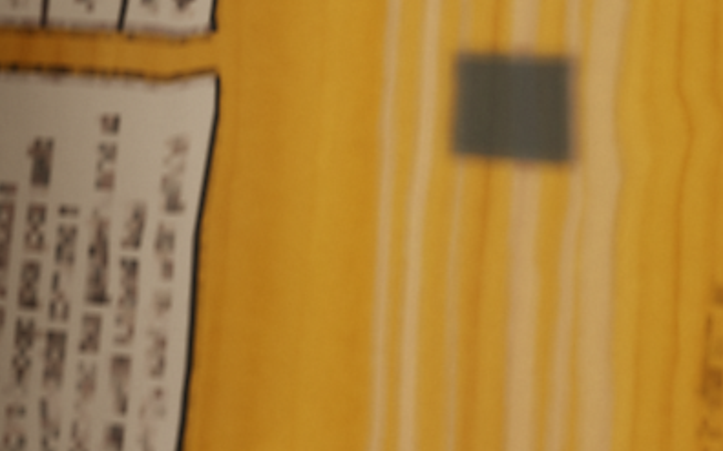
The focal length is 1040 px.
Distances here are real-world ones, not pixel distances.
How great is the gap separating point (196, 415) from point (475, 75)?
2.7cm

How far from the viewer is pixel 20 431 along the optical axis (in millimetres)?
63

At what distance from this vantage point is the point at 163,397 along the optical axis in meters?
0.063

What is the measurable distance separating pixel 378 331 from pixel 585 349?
0.040ft

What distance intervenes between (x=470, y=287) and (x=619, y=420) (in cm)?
1.2

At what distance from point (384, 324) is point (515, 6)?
21 millimetres

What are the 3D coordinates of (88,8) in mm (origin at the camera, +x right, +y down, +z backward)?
(-17, -14, -65)

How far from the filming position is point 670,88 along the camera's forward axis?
62mm

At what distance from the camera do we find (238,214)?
0.208ft

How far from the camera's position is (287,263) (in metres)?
0.063

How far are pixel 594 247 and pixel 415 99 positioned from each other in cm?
1.4

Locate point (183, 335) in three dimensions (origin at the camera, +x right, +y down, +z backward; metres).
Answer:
(-0.011, 0.007, -0.063)

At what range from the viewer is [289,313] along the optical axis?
63 mm

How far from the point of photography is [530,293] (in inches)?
2.44

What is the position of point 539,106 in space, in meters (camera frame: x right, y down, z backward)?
(0.011, -0.007, -0.063)

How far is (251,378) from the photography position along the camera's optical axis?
6.2 centimetres

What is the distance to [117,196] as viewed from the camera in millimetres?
64
